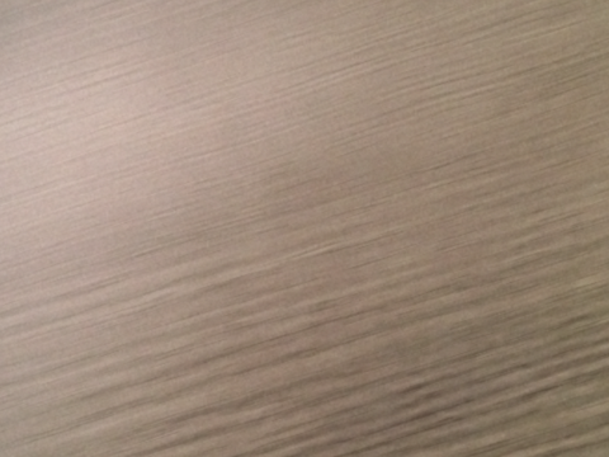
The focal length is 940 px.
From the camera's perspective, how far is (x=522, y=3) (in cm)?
17.6

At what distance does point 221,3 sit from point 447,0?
4.2 centimetres

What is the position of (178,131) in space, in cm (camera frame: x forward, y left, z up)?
(17.8, 2.4, 1.8)

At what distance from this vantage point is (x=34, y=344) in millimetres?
185

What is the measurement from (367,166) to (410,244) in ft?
0.06

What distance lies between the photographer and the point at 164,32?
0.17 meters

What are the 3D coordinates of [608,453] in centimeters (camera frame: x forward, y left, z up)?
(19.4, -6.2, -4.6)

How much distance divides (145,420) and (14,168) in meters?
0.06

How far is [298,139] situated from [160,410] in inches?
2.41

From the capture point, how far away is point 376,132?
0.589 ft

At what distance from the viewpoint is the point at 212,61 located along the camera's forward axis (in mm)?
176

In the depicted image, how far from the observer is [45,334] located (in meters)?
0.18

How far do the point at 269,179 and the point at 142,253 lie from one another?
2.9 cm

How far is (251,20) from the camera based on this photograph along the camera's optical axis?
175mm

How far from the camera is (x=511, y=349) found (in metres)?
0.19

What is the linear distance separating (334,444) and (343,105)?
0.07 meters

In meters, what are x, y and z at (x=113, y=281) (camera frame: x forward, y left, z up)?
(0.183, 0.037, -0.010)

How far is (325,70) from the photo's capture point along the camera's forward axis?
0.581 ft
